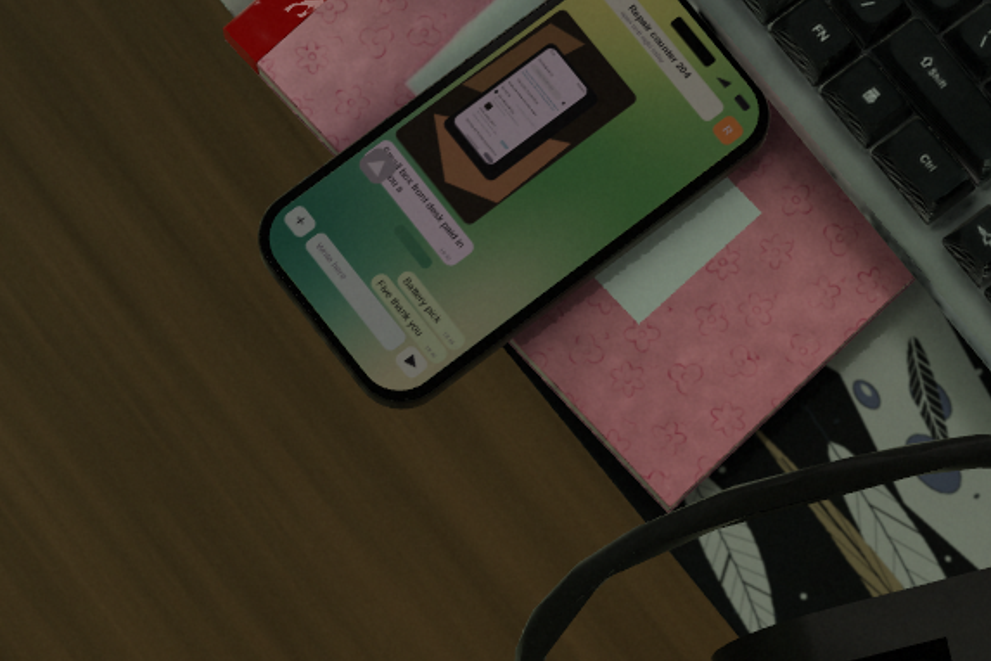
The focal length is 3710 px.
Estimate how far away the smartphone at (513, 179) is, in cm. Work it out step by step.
True size ≈ 7.4 cm
Opposite edges: (438, 79), (589, 280)
Apparent size = √((589 − 438)² + (280 − 79)²) = 251 px
Depth = focal length × true size / apparent size = 3710 × 7.4 / 251 = 109.4 cm
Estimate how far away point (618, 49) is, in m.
1.086
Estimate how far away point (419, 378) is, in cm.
106.2
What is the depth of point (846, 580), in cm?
107.1
